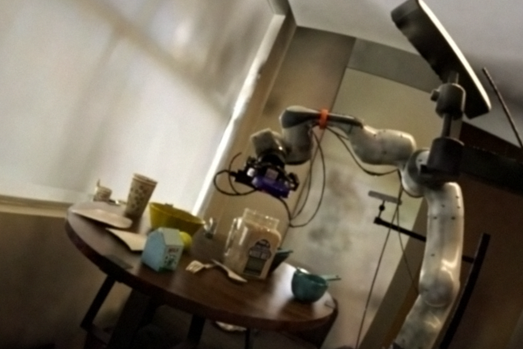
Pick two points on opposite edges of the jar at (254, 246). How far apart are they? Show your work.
Real span ≈ 12.4 cm
Edge pixels: (228, 236), (275, 254)
Apparent span = √((275 − 228)² + (254 − 236)²) = 50 px
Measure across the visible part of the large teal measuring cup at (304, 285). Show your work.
Real span ≈ 8.4 cm
Edge pixels: (291, 279), (323, 295)
Apparent span = √((323 − 291)² + (295 − 279)²) = 36 px
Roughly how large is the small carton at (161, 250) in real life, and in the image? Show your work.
Real span ≈ 8.1 cm
Edge pixels: (156, 270), (169, 228)
Apparent span = √((169 − 156)² + (270 − 228)²) = 44 px
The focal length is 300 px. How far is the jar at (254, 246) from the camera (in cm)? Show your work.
Distance from the camera = focal length × real span / apparent span = 300 × 12.4 / 50 = 74.4 cm
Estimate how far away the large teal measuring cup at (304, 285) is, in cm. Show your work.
Distance from the camera = focal length × real span / apparent span = 300 × 8.4 / 36 = 70.0 cm
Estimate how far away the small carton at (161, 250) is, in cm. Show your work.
Distance from the camera = focal length × real span / apparent span = 300 × 8.1 / 44 = 55.2 cm
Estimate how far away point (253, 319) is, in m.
0.485
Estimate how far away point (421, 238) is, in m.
1.294
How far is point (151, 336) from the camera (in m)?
1.070
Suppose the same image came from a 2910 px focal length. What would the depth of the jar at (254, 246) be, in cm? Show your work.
Distance from the camera = focal length × real span / apparent span = 2910 × 12.4 / 50 = 721.7 cm
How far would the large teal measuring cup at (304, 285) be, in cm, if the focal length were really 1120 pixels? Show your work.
Distance from the camera = focal length × real span / apparent span = 1120 × 8.4 / 36 = 261.3 cm
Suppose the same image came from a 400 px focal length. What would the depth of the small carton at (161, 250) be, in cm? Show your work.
Distance from the camera = focal length × real span / apparent span = 400 × 8.1 / 44 = 73.6 cm
